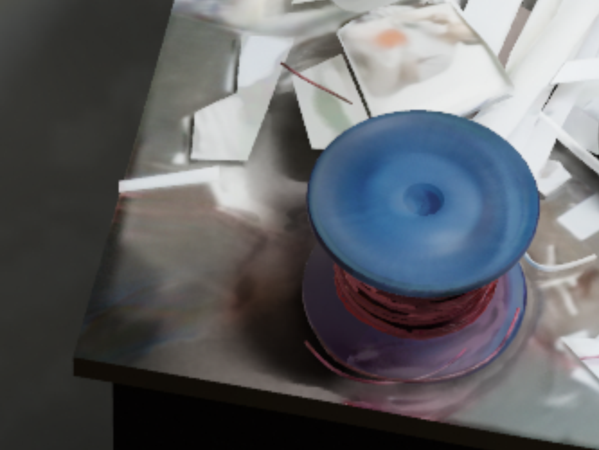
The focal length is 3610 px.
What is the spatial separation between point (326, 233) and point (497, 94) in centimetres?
19.7

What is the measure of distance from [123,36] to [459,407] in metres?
0.67

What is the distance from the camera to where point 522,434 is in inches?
86.98

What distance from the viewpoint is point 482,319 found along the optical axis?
88.24 inches

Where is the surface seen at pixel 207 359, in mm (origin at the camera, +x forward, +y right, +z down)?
(2236, -57, 83)

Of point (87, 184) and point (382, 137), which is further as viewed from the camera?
point (87, 184)

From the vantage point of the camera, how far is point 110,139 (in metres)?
2.90

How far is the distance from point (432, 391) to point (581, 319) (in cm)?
11.1

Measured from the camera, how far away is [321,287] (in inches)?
88.87

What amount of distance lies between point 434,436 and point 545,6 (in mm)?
332

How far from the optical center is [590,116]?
2.34 meters

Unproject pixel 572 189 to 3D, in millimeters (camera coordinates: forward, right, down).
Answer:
(2328, 176, -23)

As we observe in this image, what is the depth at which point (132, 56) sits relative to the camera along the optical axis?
2809mm

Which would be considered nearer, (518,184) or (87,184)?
(518,184)

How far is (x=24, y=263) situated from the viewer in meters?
3.05

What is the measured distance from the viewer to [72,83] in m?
2.85
